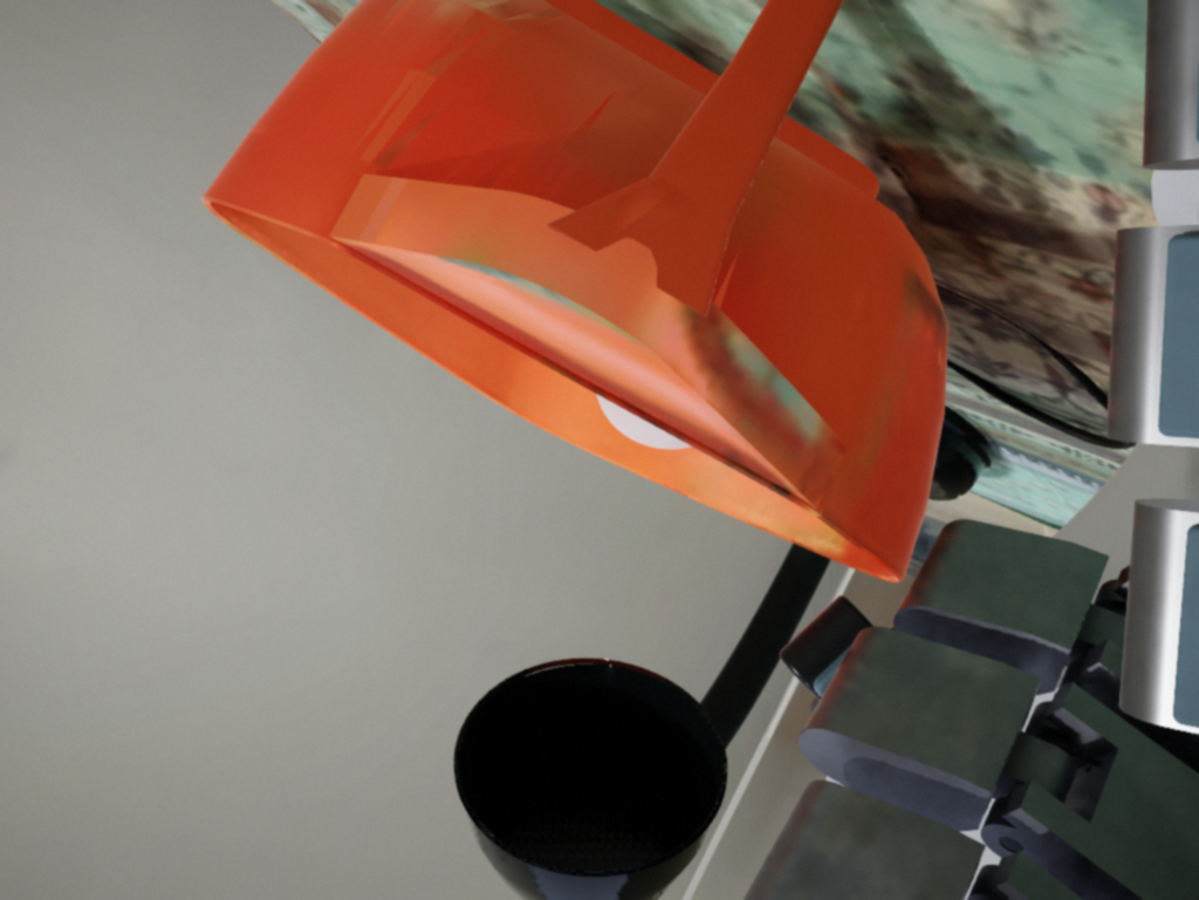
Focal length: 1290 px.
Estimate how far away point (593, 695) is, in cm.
67.7
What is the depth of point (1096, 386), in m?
0.52
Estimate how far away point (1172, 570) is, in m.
0.14
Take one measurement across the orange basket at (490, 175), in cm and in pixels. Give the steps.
Actual size ≈ 22.3 cm
Edge pixels: (316, 48), (948, 329)
Apparent size = sqrt((948 - 316)^2 + (329 - 48)^2) = 692 px
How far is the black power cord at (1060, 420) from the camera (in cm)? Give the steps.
Actual size ≈ 7.5 cm
Edge pixels: (967, 379), (1124, 448)
Apparent size = sqrt((1124 - 967)^2 + (448 - 379)^2) = 171 px
Distance = focal length * actual size / apparent size = 1290 * 7.5 / 171 = 56.6 cm
